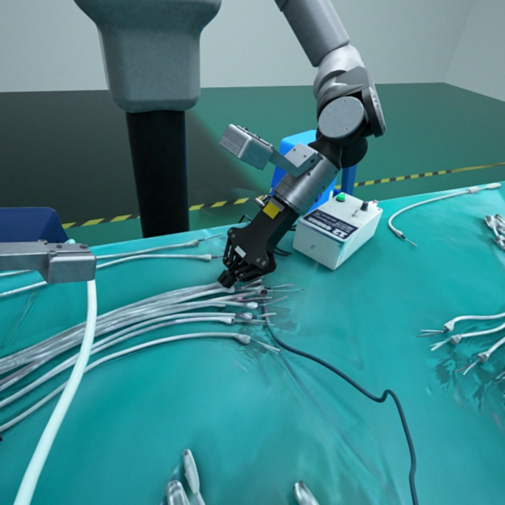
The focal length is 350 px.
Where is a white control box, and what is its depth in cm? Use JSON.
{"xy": [340, 226], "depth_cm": 60.1}
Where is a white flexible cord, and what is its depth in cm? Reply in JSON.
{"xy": [87, 341], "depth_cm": 33.4}
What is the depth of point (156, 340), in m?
0.455
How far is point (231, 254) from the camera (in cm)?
50.4
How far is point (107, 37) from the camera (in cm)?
61.6
